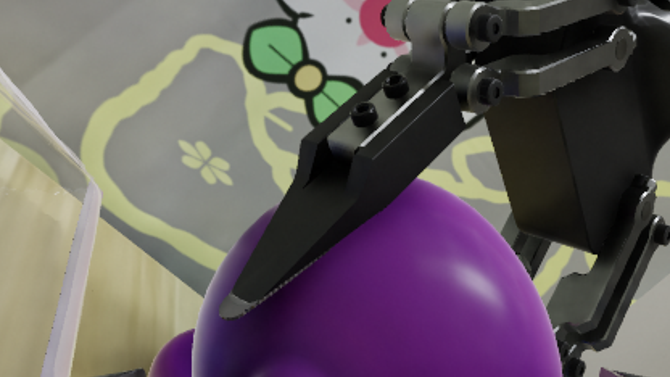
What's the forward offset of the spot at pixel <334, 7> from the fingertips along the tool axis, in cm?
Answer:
That'd be 40.0 centimeters.
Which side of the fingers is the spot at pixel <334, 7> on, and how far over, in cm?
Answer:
Just about 4.2 centimeters left.
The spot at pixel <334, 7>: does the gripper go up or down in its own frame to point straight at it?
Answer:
You'd move up.
